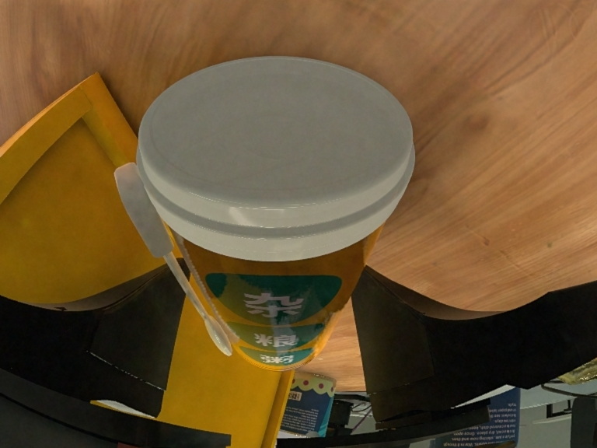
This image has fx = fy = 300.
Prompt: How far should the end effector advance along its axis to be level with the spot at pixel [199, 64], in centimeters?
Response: 2.6 cm

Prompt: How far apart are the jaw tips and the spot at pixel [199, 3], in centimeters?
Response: 10.9 cm

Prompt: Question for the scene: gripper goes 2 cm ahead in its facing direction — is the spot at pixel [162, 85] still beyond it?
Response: yes

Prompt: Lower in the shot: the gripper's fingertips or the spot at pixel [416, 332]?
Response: the spot at pixel [416, 332]

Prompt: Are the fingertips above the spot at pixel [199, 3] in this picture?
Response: no

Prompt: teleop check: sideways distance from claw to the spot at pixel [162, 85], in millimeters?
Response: left: 40 mm

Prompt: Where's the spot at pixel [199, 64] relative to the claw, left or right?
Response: left

